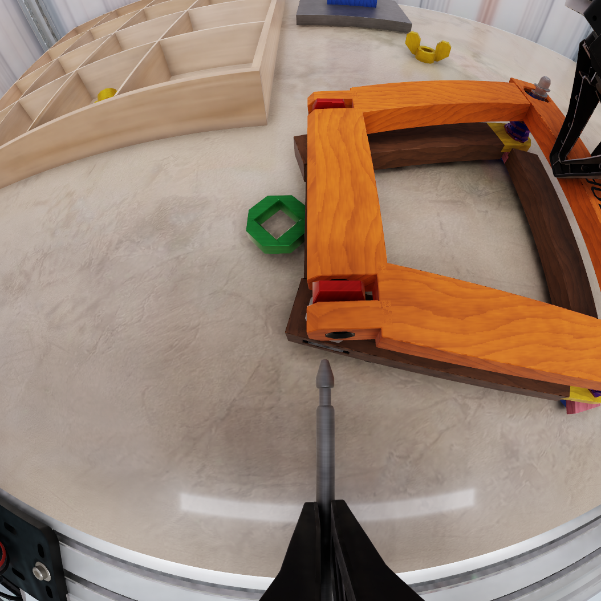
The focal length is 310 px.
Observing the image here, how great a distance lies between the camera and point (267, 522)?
0.121 metres

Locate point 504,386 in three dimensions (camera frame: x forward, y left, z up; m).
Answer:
(0.119, -0.096, -0.041)

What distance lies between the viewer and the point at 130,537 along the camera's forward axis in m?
0.115

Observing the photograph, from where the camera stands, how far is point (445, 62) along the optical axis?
0.252 m

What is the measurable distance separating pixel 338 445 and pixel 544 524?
0.469 ft

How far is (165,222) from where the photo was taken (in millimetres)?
180

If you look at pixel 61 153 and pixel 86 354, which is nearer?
pixel 86 354

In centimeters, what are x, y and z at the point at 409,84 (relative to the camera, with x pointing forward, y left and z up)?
(13.9, -6.2, 12.4)

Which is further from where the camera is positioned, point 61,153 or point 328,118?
point 61,153

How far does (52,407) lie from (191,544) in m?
0.117

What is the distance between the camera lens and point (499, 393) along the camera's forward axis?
0.136 metres

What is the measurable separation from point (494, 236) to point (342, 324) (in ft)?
0.468

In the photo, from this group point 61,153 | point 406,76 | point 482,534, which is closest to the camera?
point 482,534

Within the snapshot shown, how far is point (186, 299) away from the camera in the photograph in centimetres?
16.1

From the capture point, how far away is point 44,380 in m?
0.146

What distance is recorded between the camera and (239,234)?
0.174m

